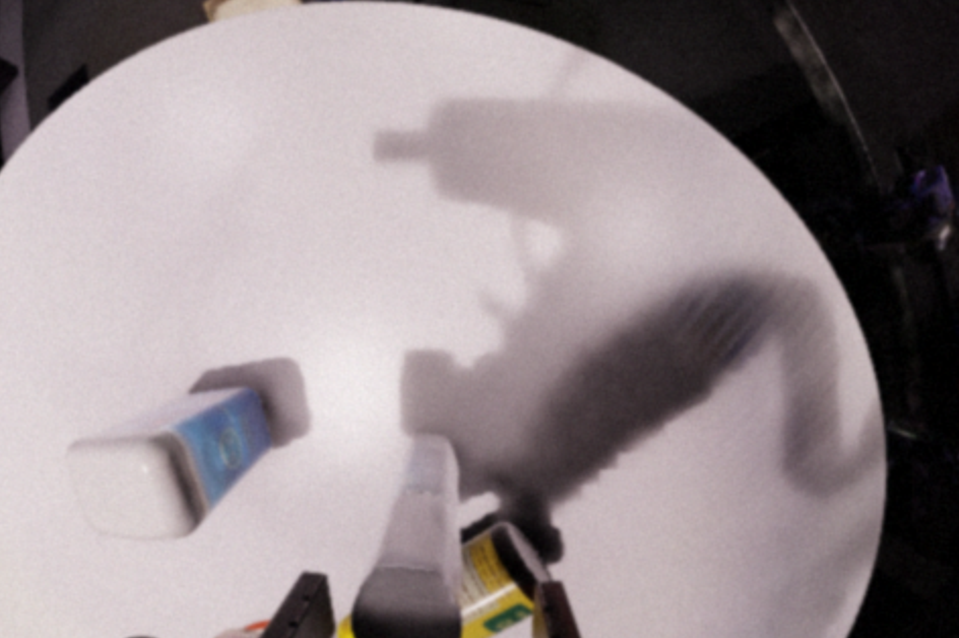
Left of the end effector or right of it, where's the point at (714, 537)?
Right
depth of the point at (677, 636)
Roughly 8.5 inches
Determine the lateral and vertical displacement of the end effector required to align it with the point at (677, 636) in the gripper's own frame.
5.9 inches to the right, 5.5 inches down
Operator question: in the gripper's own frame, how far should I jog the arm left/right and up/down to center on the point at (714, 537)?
6.3 inches to the right, 2.3 inches down
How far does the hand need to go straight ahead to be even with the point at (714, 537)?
Roughly 4.6 inches
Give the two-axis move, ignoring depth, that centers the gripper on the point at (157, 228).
6.5 inches to the left, 4.9 inches up
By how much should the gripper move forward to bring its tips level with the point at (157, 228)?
Roughly 4.2 inches
